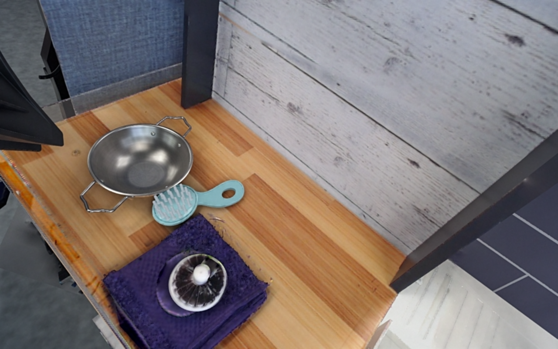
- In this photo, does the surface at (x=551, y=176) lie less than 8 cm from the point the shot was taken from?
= no
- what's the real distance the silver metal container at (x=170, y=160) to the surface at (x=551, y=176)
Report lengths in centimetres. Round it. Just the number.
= 33
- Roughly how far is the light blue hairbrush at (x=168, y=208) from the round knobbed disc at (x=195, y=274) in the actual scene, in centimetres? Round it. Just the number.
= 9
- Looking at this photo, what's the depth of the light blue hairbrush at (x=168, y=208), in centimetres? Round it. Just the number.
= 31
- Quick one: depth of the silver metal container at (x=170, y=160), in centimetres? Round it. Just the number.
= 36
